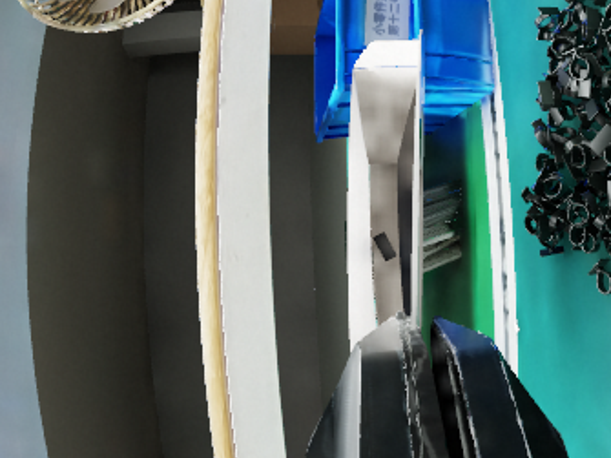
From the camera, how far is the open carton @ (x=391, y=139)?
Approximately 204 millimetres.
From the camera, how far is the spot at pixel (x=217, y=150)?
Approximately 382 millimetres.
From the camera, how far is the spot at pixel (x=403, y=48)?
Approximately 103 millimetres.
